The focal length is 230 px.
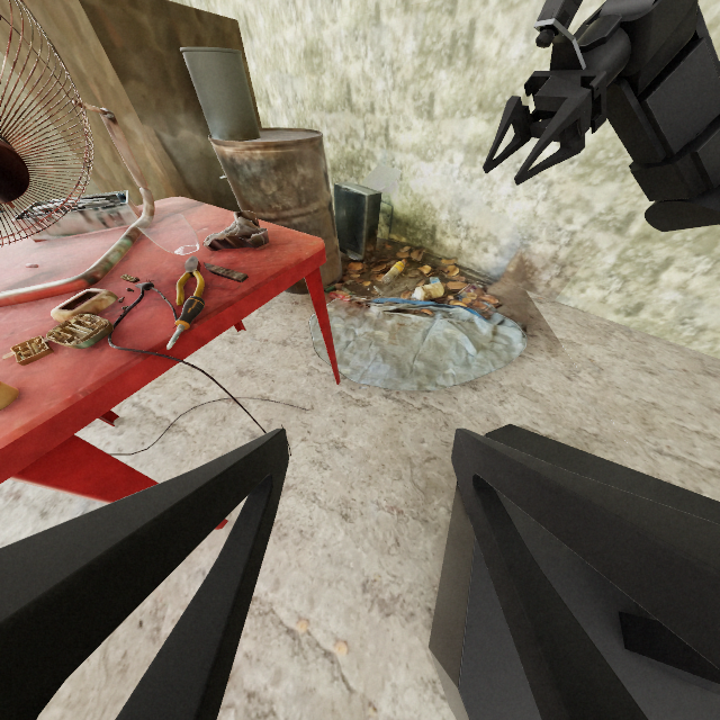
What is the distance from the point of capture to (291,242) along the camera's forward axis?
0.582 metres

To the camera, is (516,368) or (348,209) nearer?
(516,368)

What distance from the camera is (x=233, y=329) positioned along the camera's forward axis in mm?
1304

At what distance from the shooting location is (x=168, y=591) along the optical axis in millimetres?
620

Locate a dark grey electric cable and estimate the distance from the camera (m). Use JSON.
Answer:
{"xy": [136, 302], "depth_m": 0.411}

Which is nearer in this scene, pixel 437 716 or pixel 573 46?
pixel 573 46

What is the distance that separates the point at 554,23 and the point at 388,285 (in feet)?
4.528

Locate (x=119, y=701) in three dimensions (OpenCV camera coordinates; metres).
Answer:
(-0.541, 0.769, 0.509)

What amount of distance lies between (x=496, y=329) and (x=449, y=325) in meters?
0.291

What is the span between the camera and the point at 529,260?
1.462 metres

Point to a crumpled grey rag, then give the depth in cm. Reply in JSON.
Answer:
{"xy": [237, 233], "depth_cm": 53.1}

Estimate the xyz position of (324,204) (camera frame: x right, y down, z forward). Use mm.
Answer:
(-194, -853, 1238)

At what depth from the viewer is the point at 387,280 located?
5.121 ft

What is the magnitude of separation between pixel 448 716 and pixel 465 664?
28.8 centimetres

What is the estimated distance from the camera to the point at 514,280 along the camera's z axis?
158.3 centimetres

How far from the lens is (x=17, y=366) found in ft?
1.050

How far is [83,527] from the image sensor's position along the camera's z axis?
0.028m

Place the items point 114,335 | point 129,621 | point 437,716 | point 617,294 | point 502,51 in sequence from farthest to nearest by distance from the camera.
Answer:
1. point 617,294
2. point 502,51
3. point 129,621
4. point 437,716
5. point 114,335

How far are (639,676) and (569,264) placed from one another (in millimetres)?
1657
